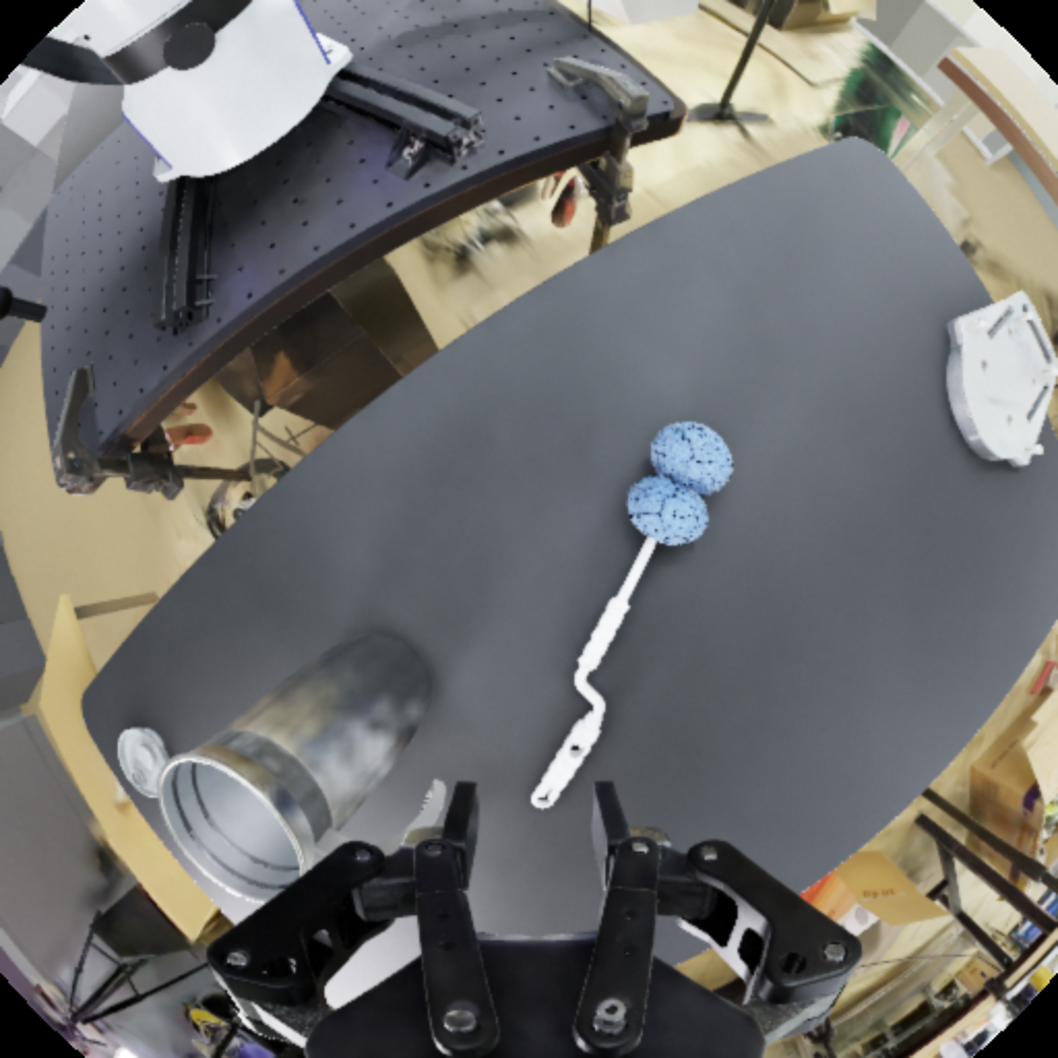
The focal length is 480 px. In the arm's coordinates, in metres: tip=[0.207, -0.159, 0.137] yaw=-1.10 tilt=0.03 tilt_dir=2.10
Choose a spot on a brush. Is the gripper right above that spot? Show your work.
Brush: pixel (670, 505)
Going straight down, the gripper lands at: (540, 646)
Error right in the picture ~ 0.086 m
Error up in the picture ~ 0.111 m
Picture right, in the arm's axes = (cos(yaw), sin(yaw)) = (cos(-1.10), sin(-1.10)) = (0.454, -0.891)
Picture up, in the arm's axes = (-sin(yaw), cos(yaw)) = (0.891, 0.454)
Move = error right * picture right + error up * picture up = 0.086 * (0.454, -0.891) + 0.111 * (0.891, 0.454) = (0.138, -0.026) m
Target = tip + move = (0.207, -0.159) + (0.138, -0.026) = (0.345, -0.185) m
Length of the move = sqrt(0.138**2 + (-0.026)**2) = 0.140 m
Lined up (within 0.02 m)? 0.140 >= 0.02, so no
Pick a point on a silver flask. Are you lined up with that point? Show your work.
Silver flask: pixel (215, 798)
Going straight down, the gripper lands at: (540, 646)
Error right in the picture ~ -0.172 m
Error up in the picture ~ -0.049 m
Picture right, in the arm's axes = (cos(yaw), sin(yaw)) = (cos(-1.10), sin(-1.10)) = (0.454, -0.891)
Picture up, in the arm's axes = (-sin(yaw), cos(yaw)) = (0.891, 0.454)
Move = error right * picture right + error up * picture up = -0.172 * (0.454, -0.891) + (-0.049) * (0.891, 0.454) = (-0.122, 0.131) m
Target = tip + move = (0.207, -0.159) + (-0.122, 0.131) = (0.085, -0.028) m
Length of the move = sqrt((-0.122)**2 + 0.131**2) = 0.179 m
Lined up (within 0.02 m)? 0.179 >= 0.02, so no
